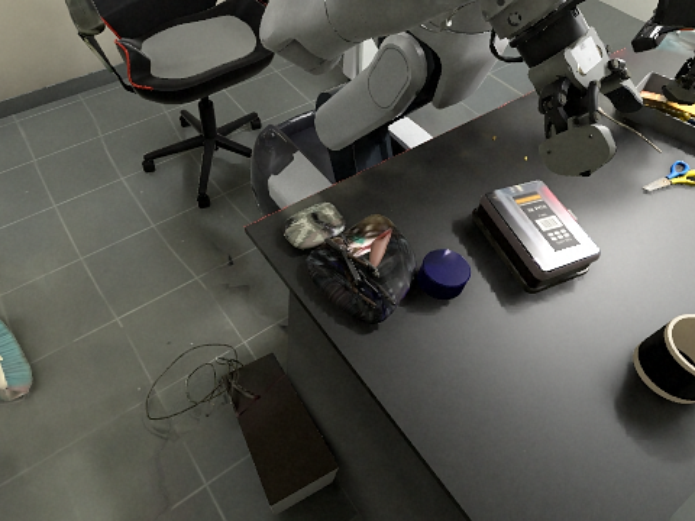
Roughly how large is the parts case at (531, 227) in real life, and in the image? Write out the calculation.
Real span ≈ 17.0 cm
Edges: (504, 188), (569, 280)
Span in pixels = sqrt((569 - 504)^2 + (280 - 188)^2) = 113 px
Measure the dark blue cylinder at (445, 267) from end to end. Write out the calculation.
Real span ≈ 7.4 cm
Edges: (432, 296), (454, 251)
Span in pixels = sqrt((454 - 432)^2 + (296 - 251)^2) = 50 px
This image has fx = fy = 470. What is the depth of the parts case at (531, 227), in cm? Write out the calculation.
Distance from the camera = focal length * real span / span in pixels = 470 * 17.0 / 113 = 70.7 cm
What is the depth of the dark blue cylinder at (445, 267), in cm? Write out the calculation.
Distance from the camera = focal length * real span / span in pixels = 470 * 7.4 / 50 = 69.6 cm
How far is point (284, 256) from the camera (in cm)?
72.5
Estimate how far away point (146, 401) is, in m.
1.380
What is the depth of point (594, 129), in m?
0.412
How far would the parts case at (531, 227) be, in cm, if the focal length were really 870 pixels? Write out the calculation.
Distance from the camera = focal length * real span / span in pixels = 870 * 17.0 / 113 = 130.9 cm
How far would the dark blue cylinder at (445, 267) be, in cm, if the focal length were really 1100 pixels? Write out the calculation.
Distance from the camera = focal length * real span / span in pixels = 1100 * 7.4 / 50 = 162.8 cm
